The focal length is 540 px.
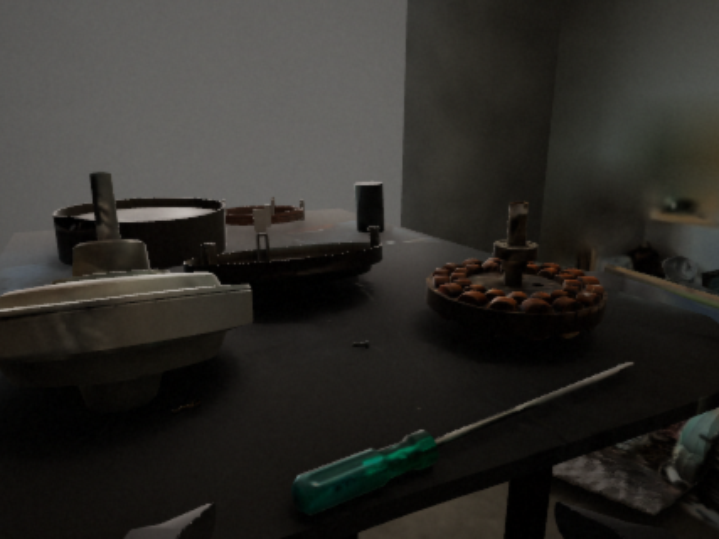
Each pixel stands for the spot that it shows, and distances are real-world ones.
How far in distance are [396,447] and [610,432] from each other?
14.1 cm

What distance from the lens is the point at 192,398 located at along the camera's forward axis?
14.11 inches

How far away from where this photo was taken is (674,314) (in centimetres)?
52.8

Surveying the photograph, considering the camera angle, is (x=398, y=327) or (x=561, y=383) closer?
(x=561, y=383)

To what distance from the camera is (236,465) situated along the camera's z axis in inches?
11.40

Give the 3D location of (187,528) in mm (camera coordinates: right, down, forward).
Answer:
(-41, 62, 129)

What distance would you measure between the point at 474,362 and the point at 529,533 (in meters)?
0.298

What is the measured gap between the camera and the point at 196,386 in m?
0.374

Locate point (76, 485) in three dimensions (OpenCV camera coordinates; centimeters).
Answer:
(-14.4, 11.0, 27.1)

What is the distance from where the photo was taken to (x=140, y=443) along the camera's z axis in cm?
30.7

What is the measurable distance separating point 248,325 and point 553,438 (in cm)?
27.2

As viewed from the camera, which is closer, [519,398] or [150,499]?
[150,499]

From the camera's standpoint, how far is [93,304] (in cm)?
27.3

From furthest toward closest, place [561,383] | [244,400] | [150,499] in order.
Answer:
[561,383]
[244,400]
[150,499]

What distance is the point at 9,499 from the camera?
260 mm

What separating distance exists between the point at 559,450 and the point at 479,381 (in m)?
0.083

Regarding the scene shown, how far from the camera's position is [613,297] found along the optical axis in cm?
57.5
